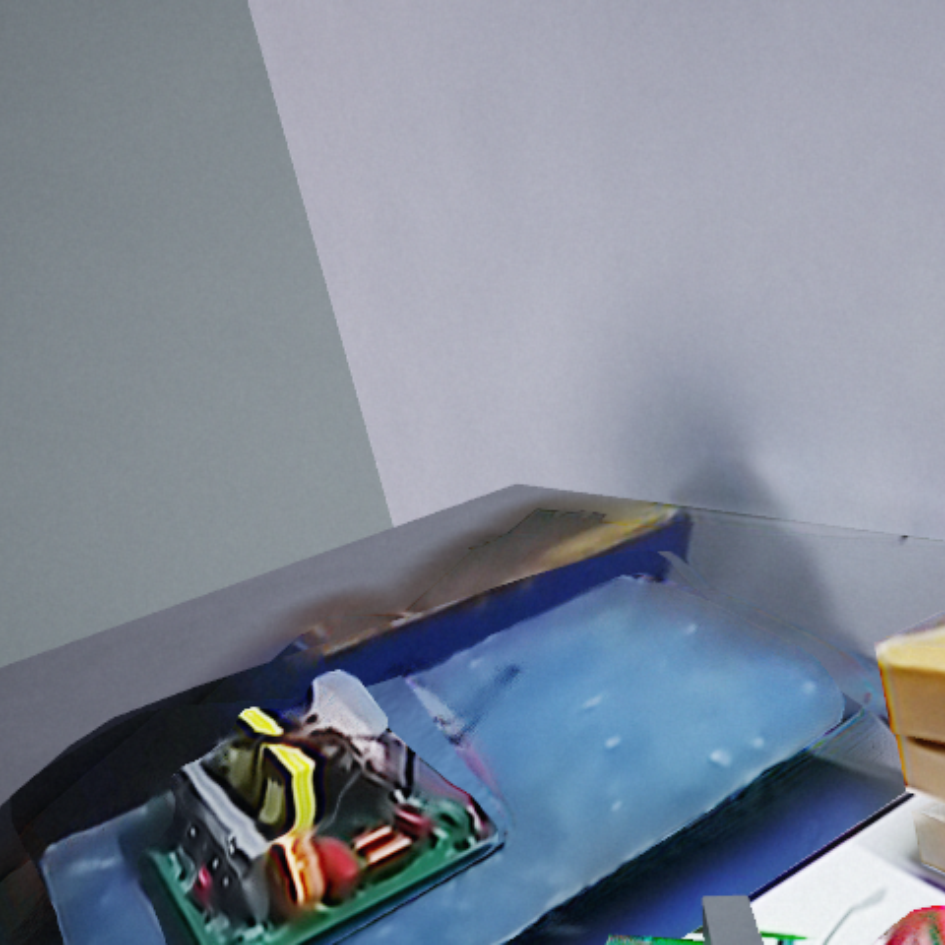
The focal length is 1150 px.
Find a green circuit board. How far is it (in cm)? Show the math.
Location: (308, 859)
Edge pixels: (151, 904), (415, 754)
Size in the image = sqrt((415 - 151)^2 + (904 - 754)^2) = 304 px
Actual size: about 17.0 cm
Distance = focal length * actual size / size in the image = 1150 * 17.0 / 304 = 64.3 cm
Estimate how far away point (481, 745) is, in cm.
80.1
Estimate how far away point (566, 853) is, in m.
0.66
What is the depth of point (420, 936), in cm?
61.8
